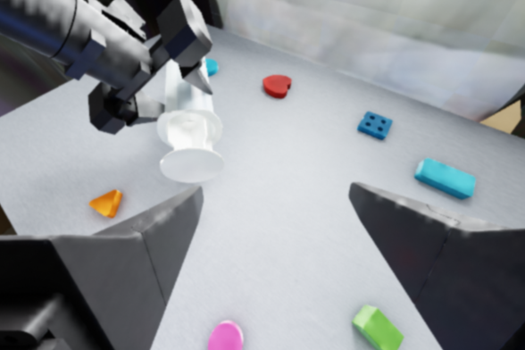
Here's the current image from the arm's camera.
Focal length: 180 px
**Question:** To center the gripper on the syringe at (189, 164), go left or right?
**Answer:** left

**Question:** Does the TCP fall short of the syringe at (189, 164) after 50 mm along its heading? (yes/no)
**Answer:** yes

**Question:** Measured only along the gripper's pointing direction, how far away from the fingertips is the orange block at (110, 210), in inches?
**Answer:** 4.7 in

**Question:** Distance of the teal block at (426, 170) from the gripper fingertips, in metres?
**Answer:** 0.297 m

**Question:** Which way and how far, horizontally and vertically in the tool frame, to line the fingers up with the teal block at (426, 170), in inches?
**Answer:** right 9.7 in; down 2.0 in

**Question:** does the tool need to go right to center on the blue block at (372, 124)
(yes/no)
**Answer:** yes

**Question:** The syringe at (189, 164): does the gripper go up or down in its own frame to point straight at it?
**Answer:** down

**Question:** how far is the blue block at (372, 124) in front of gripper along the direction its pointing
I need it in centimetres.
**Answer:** 23.8 cm

